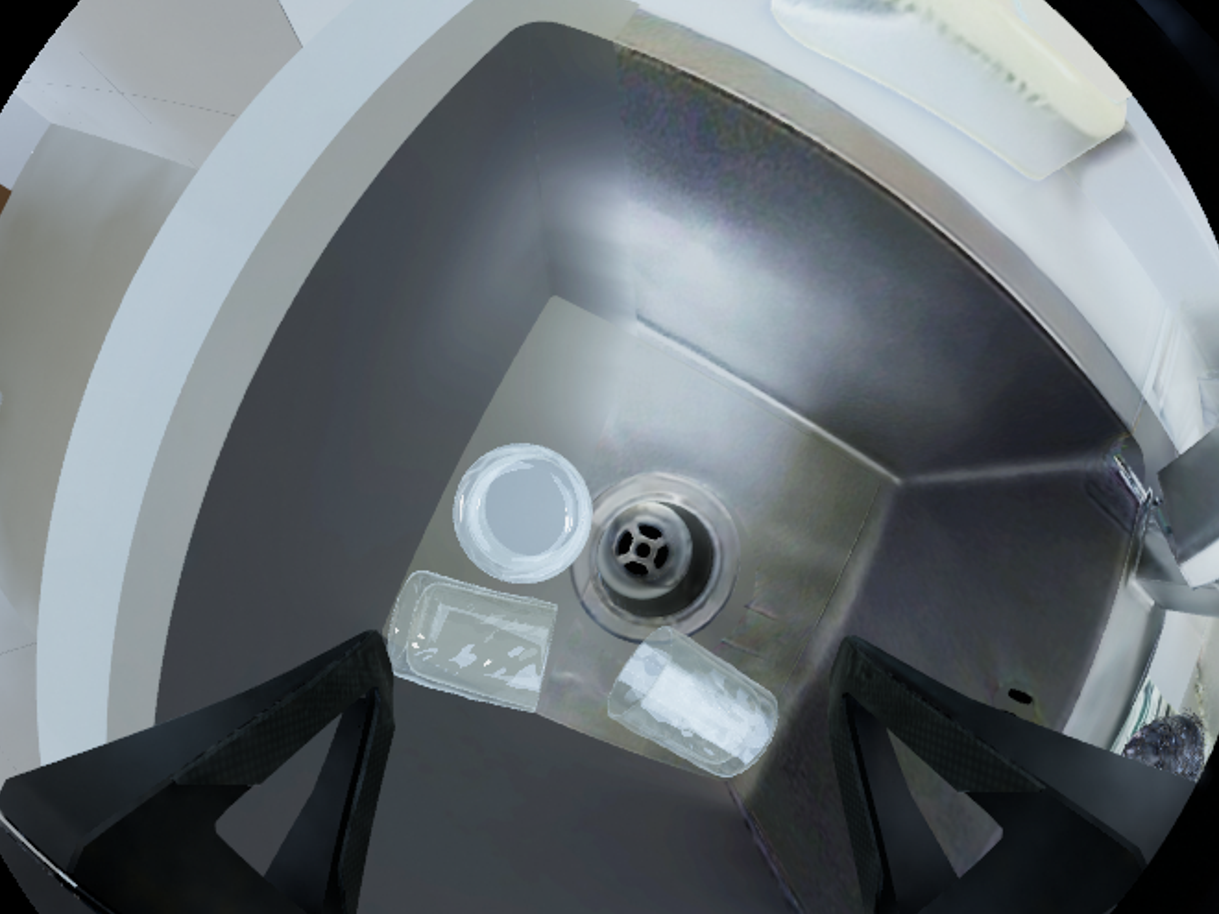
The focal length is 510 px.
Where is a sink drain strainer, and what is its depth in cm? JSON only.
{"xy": [641, 565], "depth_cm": 40.7}
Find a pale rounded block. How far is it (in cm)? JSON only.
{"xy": [865, 21], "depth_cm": 10.9}
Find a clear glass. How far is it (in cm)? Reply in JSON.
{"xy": [723, 715], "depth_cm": 27.2}
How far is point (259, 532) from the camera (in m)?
0.136
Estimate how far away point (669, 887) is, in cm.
20.3
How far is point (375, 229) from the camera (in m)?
0.125
